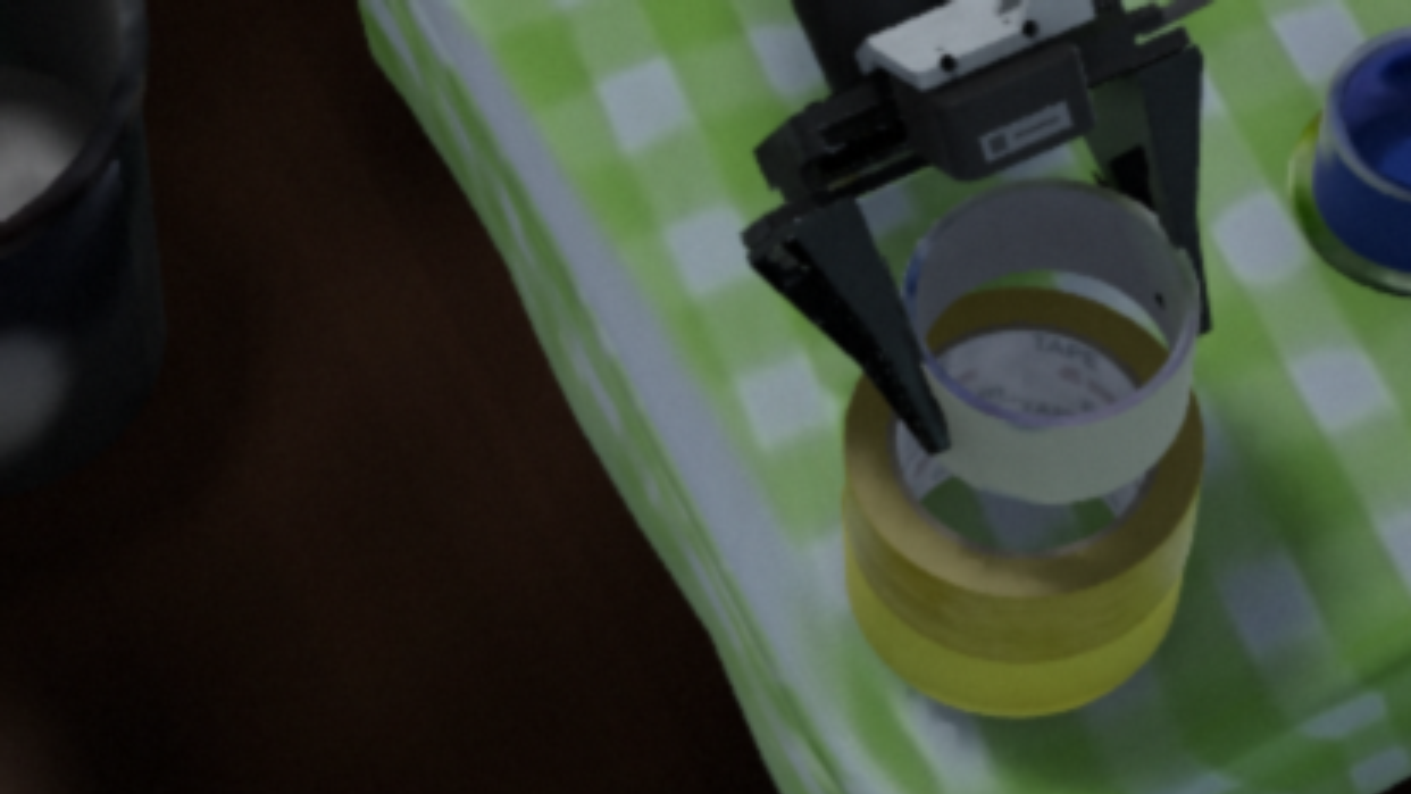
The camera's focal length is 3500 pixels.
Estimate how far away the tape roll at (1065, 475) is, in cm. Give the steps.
Physical span ≈ 9.4 cm
Edges: (1026, 177), (1092, 496)
Span in pixels = √((1092 − 1026)² + (496 − 177)²) = 326 px
Distance = focal length × physical span ÷ span in pixels = 3500 × 9.4 ÷ 326 = 100.9 cm
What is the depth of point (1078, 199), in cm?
100.8
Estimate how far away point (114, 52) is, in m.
1.673
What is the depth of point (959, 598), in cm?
102.6
